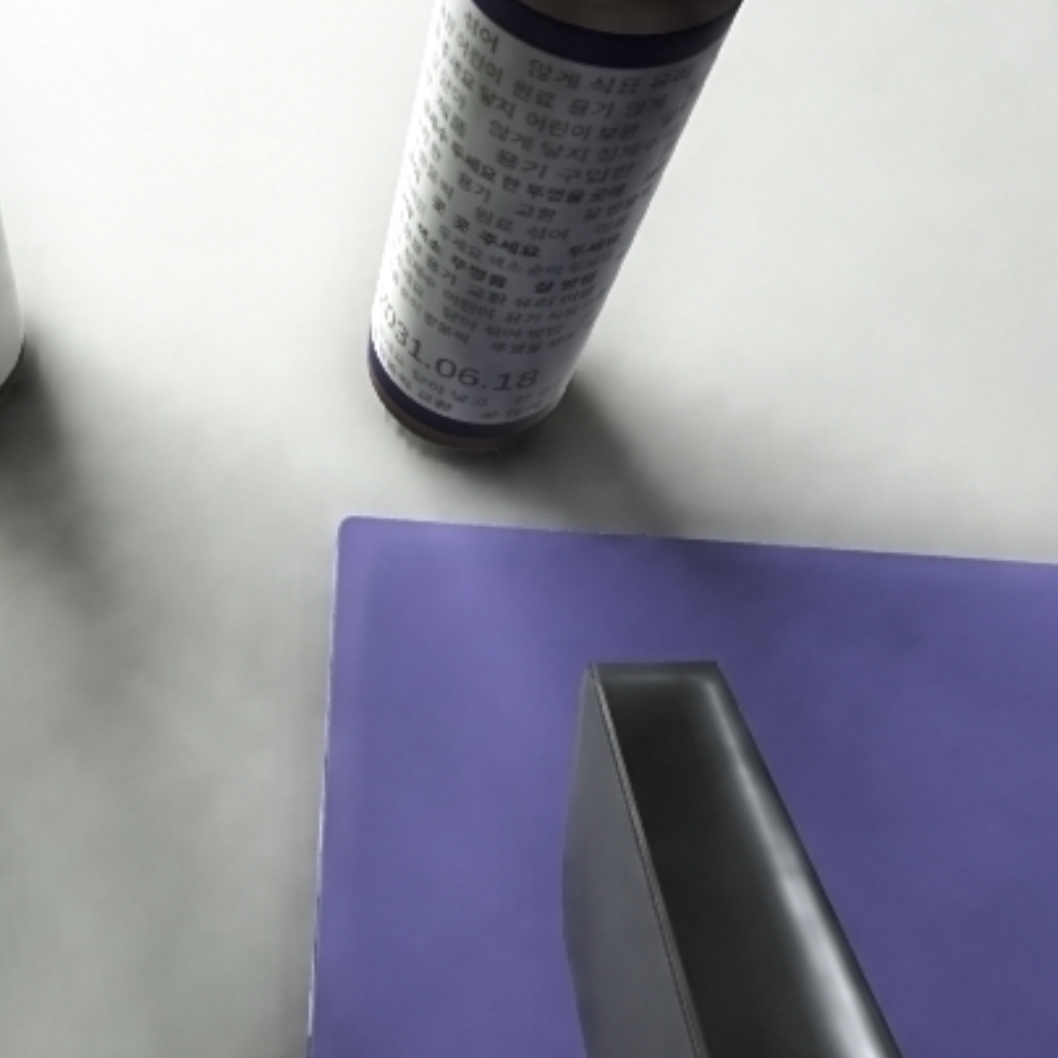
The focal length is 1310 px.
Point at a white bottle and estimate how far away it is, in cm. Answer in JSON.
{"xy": [561, 48], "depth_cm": 9.0}
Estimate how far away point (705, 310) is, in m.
0.153
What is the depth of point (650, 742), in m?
0.067
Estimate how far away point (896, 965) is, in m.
0.113
